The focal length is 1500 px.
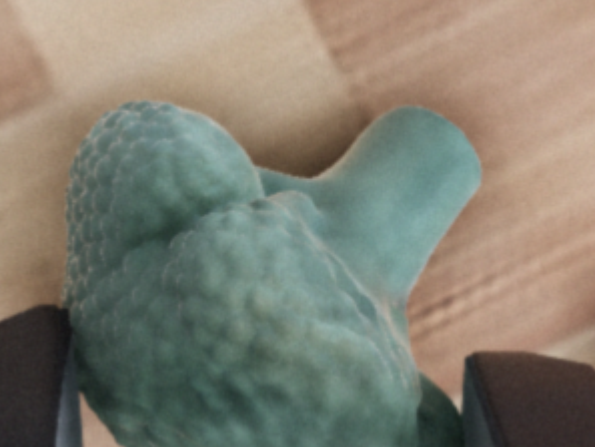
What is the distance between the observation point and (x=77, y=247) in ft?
0.525

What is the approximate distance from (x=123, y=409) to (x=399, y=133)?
0.149 feet

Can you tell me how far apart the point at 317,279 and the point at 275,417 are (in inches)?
0.55

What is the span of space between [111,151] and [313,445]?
3.7cm

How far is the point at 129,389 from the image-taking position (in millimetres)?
151

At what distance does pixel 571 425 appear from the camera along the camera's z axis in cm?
14.5

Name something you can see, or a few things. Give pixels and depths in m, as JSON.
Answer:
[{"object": "green toy vegetable", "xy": [169, 225], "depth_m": 0.151}]

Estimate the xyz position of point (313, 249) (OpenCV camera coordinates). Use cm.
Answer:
(0.2, 0.3, 14.9)

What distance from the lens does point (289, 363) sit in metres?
0.143

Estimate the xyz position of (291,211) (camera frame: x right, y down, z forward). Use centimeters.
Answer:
(-0.1, -0.1, 15.5)

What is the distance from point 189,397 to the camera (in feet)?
0.484

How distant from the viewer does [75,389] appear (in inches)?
6.30

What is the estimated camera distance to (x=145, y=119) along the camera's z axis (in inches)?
6.17

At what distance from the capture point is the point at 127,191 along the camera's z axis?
0.498 feet
